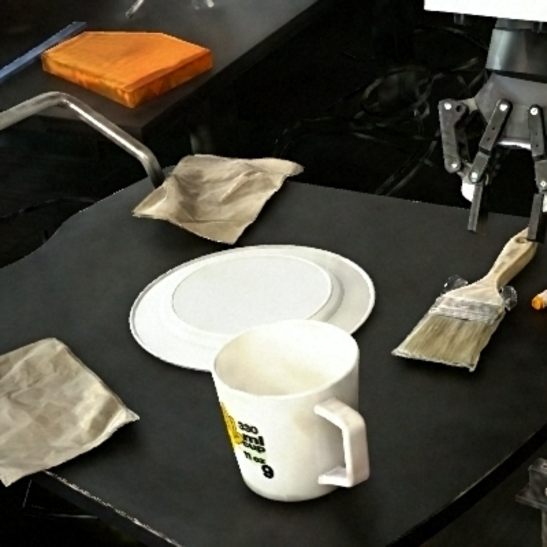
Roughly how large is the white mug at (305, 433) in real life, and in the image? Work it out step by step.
Physical size ≈ 12.0 cm
Edges: (274, 321), (322, 495)
Apparent size = √((322 - 274)² + (495 - 321)²) = 180 px
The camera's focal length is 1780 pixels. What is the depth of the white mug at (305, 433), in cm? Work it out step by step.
Distance from the camera = focal length · physical size / apparent size = 1780 · 12.0 / 180 = 118.7 cm
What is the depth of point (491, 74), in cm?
138.8
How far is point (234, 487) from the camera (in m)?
1.17
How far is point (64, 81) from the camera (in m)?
2.25
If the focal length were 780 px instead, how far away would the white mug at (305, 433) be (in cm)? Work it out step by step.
Distance from the camera = focal length · physical size / apparent size = 780 · 12.0 / 180 = 52.0 cm
